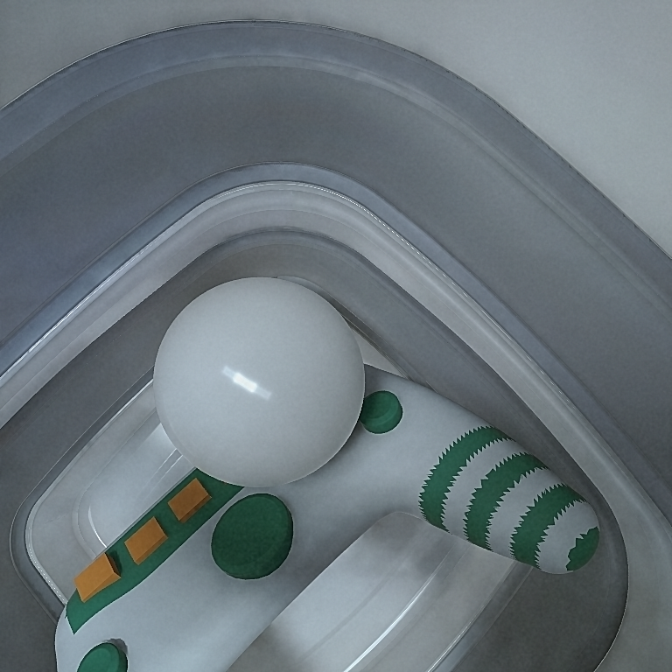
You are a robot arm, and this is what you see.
<question>How far back from the lens is the white light bulb seen at column 269, row 349? Give it in meters. Format: JSON</question>
<answer>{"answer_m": 0.16}</answer>
<question>How far back from the lens is pixel column 39, row 191? Give it in meters. Format: JSON</question>
<answer>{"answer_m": 0.12}</answer>
<question>How far back from the lens is pixel column 421, row 119? Give it in meters. Format: JSON</question>
<answer>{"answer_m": 0.12}</answer>
<question>How far back from the lens is pixel column 188, row 3? Give it in meters. Format: JSON</question>
<answer>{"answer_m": 0.10}</answer>
<question>How far back from the lens is pixel column 664, row 108? Give it in meters. Format: JSON</question>
<answer>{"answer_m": 0.09}</answer>
